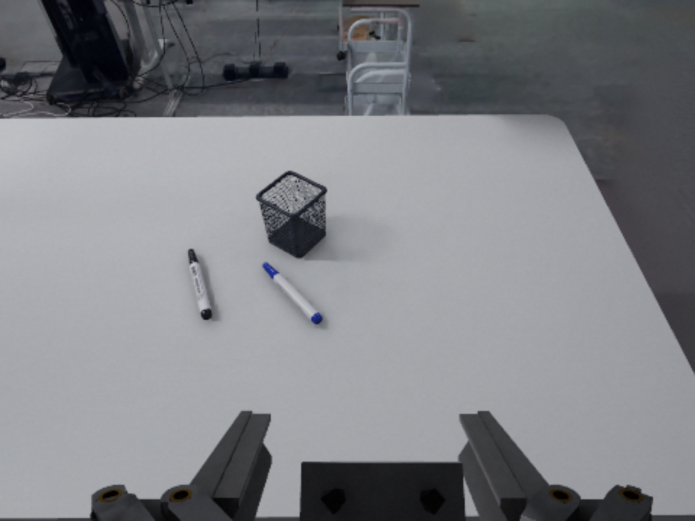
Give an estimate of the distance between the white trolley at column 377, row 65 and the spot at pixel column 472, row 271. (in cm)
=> 142.7 cm.
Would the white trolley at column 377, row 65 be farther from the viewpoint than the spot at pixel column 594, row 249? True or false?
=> True.
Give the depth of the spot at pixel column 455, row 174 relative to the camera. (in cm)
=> 88.3 cm.
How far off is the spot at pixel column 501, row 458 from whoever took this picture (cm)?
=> 16.3 cm.
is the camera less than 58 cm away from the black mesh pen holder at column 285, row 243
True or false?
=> False.
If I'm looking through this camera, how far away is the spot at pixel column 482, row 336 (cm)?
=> 65.4 cm.
